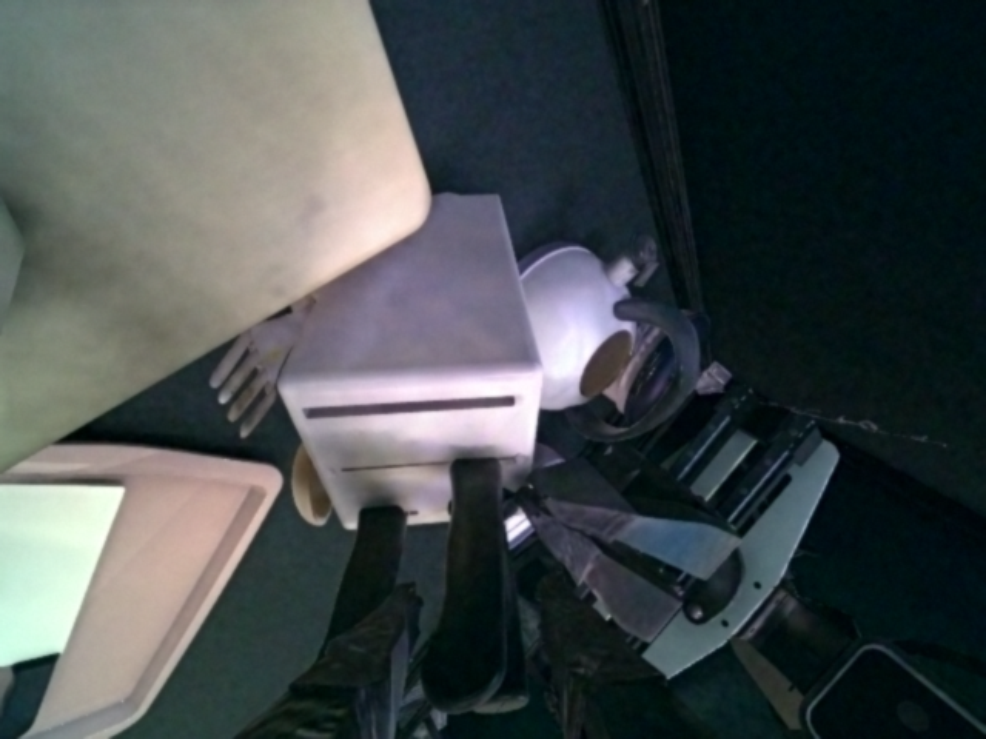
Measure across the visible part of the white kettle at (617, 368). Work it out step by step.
Real size ≈ 12.0 cm
Endpoints: (600, 258), (629, 438)
Size in pixels = √((629 − 600)² + (438 − 258)²) = 182 px
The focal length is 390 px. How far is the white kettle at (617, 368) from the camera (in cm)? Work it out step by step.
Distance from the camera = focal length × real size ÷ size in pixels = 390 × 12.0 ÷ 182 = 25.7 cm
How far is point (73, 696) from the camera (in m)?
0.223
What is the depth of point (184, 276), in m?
0.063
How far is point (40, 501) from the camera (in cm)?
15.9
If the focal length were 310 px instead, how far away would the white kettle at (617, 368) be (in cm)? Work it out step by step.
Distance from the camera = focal length × real size ÷ size in pixels = 310 × 12.0 ÷ 182 = 20.4 cm
